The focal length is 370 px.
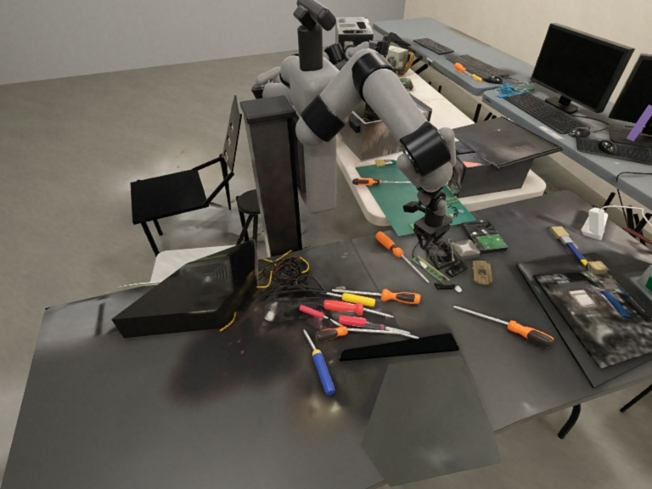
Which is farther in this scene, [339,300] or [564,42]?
[564,42]

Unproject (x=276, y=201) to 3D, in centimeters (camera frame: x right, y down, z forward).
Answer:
(-14.9, -12.8, 111.8)

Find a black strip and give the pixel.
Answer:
(373, 351)

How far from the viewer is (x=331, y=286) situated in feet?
3.784

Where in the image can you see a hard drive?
(484,232)

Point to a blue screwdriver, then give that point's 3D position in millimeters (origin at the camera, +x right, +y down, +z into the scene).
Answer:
[322,368], at (-10, 310, 930)

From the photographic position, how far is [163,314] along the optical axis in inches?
38.49

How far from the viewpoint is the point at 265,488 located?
2.511 feet

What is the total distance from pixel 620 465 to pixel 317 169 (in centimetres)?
162.6

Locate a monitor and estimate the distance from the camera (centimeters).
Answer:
[598,73], 177.9 centimeters

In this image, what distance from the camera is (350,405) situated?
2.909 ft

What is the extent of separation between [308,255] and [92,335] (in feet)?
2.180

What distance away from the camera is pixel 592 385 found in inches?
35.70

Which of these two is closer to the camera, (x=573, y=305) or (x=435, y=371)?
(x=435, y=371)

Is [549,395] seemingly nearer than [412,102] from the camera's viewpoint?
No

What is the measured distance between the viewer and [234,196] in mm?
2744

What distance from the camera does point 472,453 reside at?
2.644ft

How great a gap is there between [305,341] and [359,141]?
962 millimetres

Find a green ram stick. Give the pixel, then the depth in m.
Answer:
(426, 267), 1.200 m

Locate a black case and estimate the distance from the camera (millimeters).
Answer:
(176, 299), 1014 millimeters

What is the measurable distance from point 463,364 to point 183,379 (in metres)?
0.714

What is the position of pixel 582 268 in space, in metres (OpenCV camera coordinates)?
(0.815, 0.077, 1.184)

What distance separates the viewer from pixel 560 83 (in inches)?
77.78
